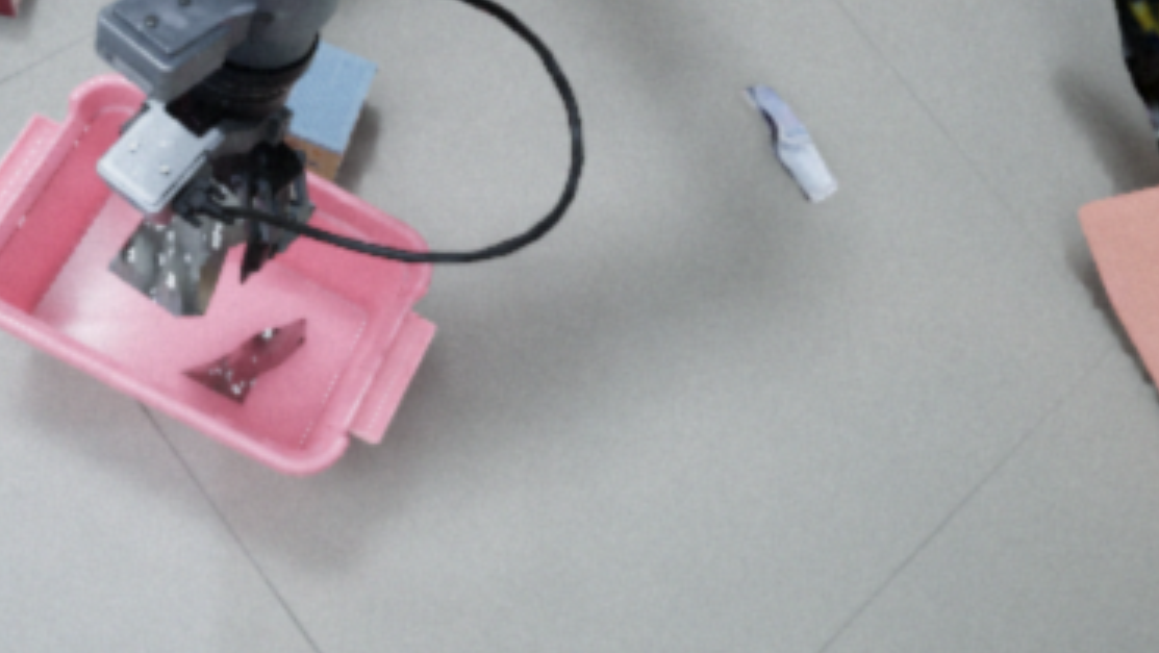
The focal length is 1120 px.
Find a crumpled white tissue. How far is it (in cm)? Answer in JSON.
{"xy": [782, 132], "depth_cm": 106.4}
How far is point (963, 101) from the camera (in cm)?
113.9
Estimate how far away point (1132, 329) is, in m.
1.062
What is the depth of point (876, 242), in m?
1.062
